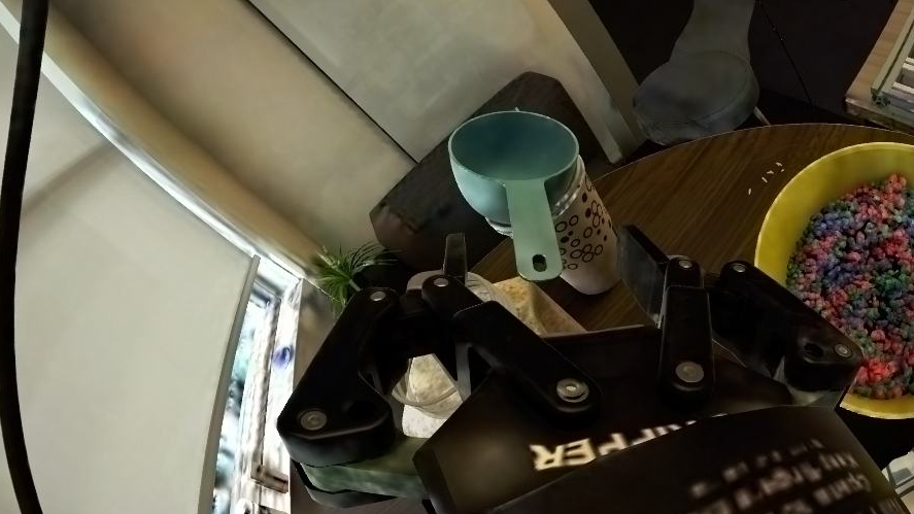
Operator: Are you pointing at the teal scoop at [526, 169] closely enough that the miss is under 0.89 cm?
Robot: no
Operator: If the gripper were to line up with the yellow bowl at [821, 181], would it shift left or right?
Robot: right
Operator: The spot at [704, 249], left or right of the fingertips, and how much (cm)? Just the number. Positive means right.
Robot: +16.6
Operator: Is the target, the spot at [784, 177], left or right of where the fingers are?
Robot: right
